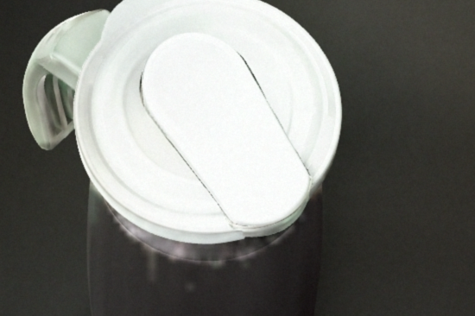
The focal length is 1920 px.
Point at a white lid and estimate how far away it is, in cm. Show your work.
Position in the image: (230, 112)
Edge pixels: (74, 101), (340, 132)
Span in pixels = sqrt((340 - 74)**2 + (132 - 101)**2) = 268 px
True span ~ 8.7 cm
Distance from the camera = focal length * true span / span in pixels = 1920 * 8.7 / 268 = 62.3 cm
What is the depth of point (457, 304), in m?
0.85
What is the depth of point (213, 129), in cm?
61.5
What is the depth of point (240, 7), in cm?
63.8
